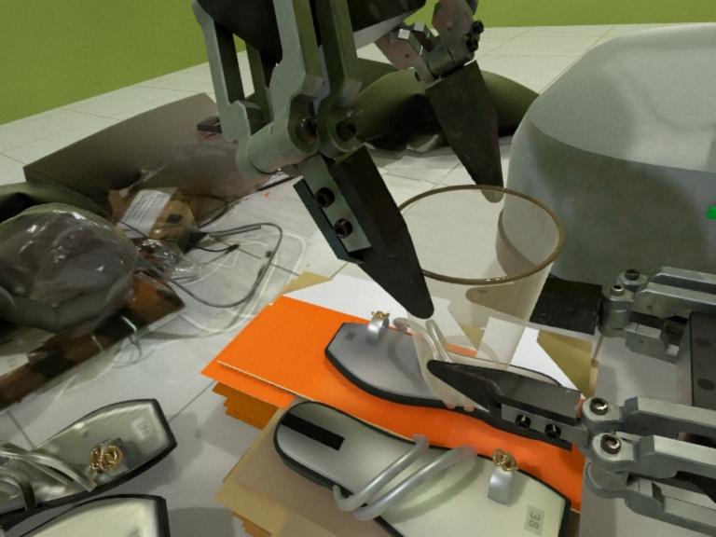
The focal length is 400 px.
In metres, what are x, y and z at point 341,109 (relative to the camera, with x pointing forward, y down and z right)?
(0.101, -0.040, -0.004)

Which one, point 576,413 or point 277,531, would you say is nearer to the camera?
point 576,413

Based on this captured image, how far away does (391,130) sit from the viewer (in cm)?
96.3

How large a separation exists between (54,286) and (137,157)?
2.038ft

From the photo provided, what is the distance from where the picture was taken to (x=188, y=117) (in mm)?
1180

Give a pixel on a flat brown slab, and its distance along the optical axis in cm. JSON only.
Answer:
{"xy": [145, 294], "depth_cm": 66.8}

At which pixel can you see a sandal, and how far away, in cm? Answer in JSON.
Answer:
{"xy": [130, 433], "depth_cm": 43.1}

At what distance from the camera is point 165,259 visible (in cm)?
71.1

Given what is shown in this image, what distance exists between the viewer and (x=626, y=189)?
36.4 cm

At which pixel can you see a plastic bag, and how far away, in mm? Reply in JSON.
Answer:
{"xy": [61, 265], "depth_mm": 493}

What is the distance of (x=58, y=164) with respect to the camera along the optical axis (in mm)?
1031

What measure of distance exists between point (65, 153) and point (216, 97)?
1.246 meters

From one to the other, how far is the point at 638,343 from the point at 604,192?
252 millimetres

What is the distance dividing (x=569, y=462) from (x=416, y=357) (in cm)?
15.5

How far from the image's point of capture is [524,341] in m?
0.430

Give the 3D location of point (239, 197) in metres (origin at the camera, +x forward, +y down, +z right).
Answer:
(0.938, -0.169, -0.282)

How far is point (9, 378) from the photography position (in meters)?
0.553

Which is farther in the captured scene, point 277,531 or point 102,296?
point 102,296

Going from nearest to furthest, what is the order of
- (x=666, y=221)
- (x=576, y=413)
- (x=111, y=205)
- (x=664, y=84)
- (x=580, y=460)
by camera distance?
1. (x=576, y=413)
2. (x=580, y=460)
3. (x=666, y=221)
4. (x=664, y=84)
5. (x=111, y=205)

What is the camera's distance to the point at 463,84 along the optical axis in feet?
0.534
